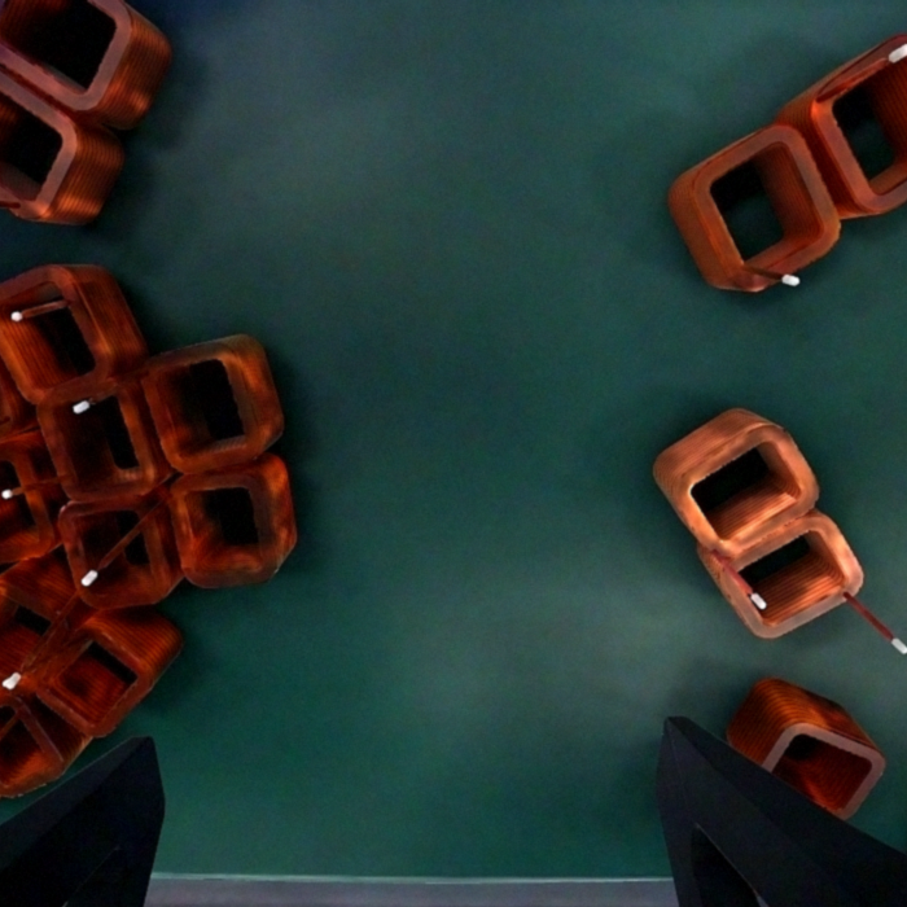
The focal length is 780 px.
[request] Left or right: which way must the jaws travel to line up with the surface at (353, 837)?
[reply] left
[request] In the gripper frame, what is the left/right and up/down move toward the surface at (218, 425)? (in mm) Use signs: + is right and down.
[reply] [-53, -12]
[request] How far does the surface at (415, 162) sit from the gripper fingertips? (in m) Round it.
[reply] 0.14
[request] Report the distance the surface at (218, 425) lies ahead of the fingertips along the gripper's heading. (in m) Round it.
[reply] 0.11
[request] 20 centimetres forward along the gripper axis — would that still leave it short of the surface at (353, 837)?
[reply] Nope.
